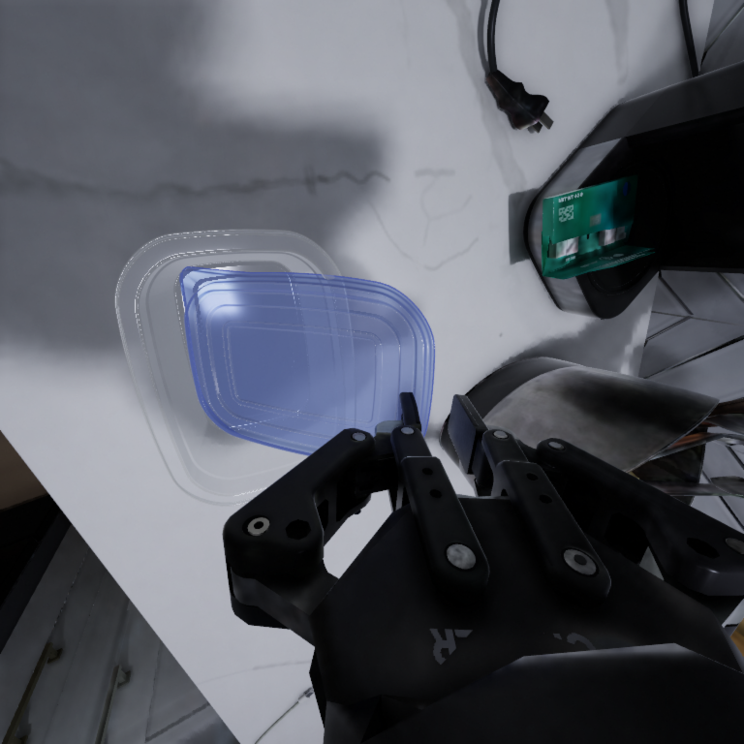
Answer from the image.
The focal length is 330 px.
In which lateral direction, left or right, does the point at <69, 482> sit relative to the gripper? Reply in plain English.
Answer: From the hand's current position, the point at <69, 482> is to the left.
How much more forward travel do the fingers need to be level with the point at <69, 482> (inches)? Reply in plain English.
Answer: Moving straight along its axis, the tool tip reaches the level of the point at <69, 482> after 1.2 in.
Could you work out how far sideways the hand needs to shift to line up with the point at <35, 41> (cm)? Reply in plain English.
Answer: To line the gripper up with the point at <35, 41>, it needs to move 19.0 cm left.
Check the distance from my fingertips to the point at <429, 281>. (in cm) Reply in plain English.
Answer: From the end effector fingertips to the point at <429, 281> it is 15.1 cm.
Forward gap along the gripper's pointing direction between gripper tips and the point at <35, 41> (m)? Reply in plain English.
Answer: Depth-wise, along the approach, the point at <35, 41> lies in front of the fingers by 0.049 m.
